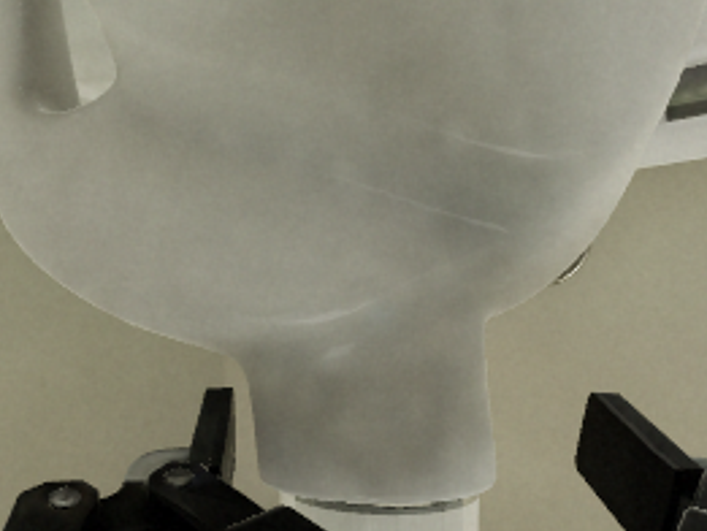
nearer of the spot at pixel (74, 475) and the spot at pixel (440, 158): the spot at pixel (440, 158)
the spot at pixel (654, 502) depth value: 133 millimetres
foreground pick, the spot at pixel (20, 253) vs the spot at pixel (323, 50): the spot at pixel (323, 50)
est. distance the spot at pixel (323, 50) to the spot at pixel (20, 253): 670 millimetres
